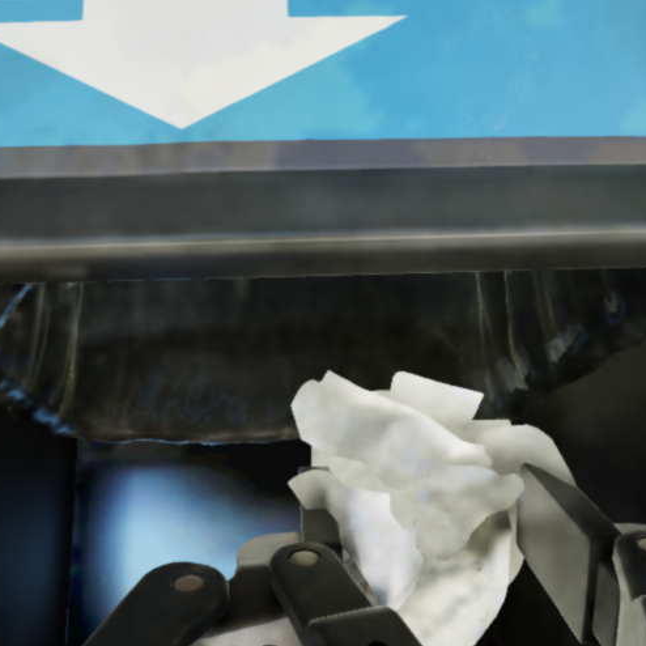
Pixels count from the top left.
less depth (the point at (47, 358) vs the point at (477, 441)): point at (477, 441)
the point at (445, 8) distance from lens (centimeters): 16.7
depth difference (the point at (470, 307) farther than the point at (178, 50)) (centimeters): 38.5
